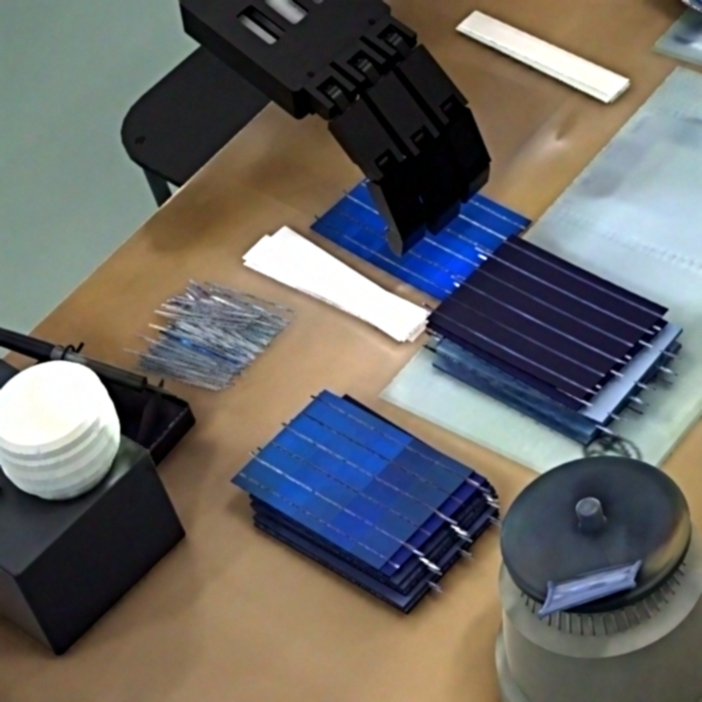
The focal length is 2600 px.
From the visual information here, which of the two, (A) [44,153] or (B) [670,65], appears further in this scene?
(A) [44,153]

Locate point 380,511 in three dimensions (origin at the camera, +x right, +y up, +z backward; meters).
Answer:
(0.021, -0.116, -1.877)

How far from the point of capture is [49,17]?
368.0cm

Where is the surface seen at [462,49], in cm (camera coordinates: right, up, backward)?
(9.6, 26.2, -225.7)

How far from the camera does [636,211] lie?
2070mm

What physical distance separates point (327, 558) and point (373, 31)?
403 millimetres

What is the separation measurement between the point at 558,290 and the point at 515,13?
0.379 metres

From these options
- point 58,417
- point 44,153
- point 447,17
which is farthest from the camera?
point 44,153

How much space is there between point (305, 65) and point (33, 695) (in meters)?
0.511

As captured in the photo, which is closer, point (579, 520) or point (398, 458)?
point (579, 520)

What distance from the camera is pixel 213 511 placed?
1.968m

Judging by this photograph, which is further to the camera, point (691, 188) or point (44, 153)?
point (44, 153)

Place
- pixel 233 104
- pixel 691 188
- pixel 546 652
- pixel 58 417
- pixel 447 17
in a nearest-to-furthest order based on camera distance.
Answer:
pixel 546 652 → pixel 58 417 → pixel 691 188 → pixel 447 17 → pixel 233 104

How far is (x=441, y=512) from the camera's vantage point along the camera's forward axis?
1864 mm

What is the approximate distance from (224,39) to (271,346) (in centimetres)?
25.2

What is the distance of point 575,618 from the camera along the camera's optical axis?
1.667m

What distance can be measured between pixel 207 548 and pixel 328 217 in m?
0.343

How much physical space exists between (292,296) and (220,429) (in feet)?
0.467

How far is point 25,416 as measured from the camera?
1833 mm

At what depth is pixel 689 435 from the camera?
1.906 meters

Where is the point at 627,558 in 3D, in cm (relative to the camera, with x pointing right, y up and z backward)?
(17.6, -13.2, -165.2)

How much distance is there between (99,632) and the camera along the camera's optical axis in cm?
191.5

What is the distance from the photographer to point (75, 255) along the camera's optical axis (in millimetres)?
3331
